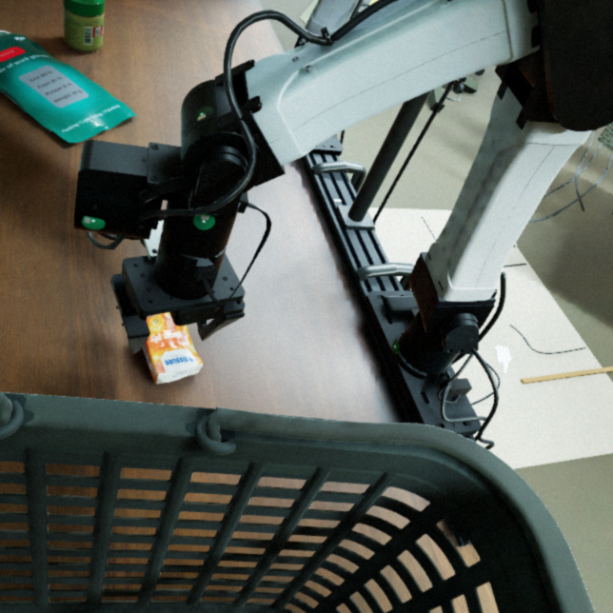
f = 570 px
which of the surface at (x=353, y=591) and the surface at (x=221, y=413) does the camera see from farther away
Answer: The surface at (x=353, y=591)
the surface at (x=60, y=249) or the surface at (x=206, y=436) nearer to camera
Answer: The surface at (x=206, y=436)
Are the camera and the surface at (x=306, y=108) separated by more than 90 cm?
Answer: No
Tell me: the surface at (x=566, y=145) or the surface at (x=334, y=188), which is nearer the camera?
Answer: The surface at (x=566, y=145)
